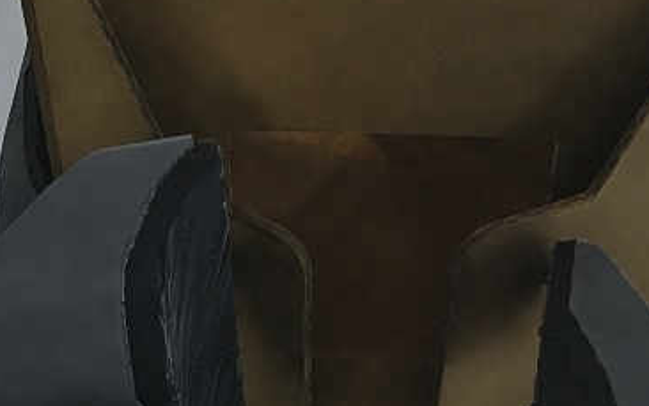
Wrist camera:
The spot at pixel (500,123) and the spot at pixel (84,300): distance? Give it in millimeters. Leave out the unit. 65
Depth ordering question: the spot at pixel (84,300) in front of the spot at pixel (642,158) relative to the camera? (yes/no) Yes
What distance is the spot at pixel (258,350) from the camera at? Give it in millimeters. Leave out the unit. 139
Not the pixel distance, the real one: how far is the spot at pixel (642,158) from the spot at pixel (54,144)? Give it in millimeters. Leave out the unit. 69
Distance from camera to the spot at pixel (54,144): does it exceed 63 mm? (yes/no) Yes
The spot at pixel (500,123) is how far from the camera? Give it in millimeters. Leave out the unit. 136
